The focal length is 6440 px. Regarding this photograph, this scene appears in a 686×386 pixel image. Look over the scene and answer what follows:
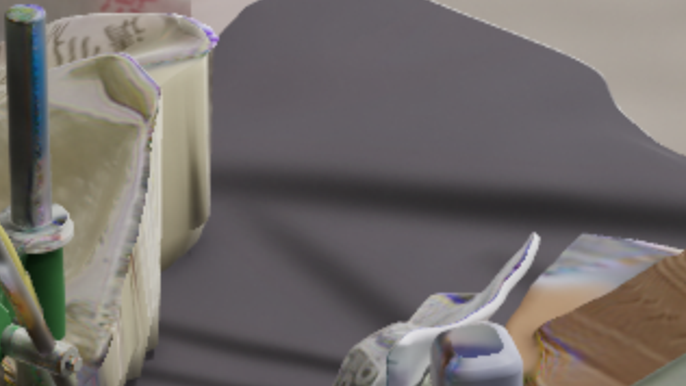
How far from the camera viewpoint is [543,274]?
15.307 ft

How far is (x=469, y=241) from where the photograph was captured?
4.932 meters

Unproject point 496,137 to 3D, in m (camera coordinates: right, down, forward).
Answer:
(0.121, -0.044, 5.078)

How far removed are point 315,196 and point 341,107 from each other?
148 mm

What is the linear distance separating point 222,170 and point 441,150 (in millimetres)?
174

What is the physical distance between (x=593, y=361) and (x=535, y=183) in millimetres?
510

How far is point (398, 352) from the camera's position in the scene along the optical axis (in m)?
4.475

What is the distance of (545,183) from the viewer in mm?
5011

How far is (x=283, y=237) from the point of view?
16.211 ft

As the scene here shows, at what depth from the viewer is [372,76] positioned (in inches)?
203.57

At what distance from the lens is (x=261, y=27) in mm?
5249

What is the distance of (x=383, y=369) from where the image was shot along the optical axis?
15.022ft

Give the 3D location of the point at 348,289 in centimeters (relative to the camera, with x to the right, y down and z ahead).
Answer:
(0.4, 7.3, 486.9)

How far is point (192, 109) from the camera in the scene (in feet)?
15.923

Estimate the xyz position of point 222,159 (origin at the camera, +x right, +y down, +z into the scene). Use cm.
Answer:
(-9.5, -2.6, 505.2)
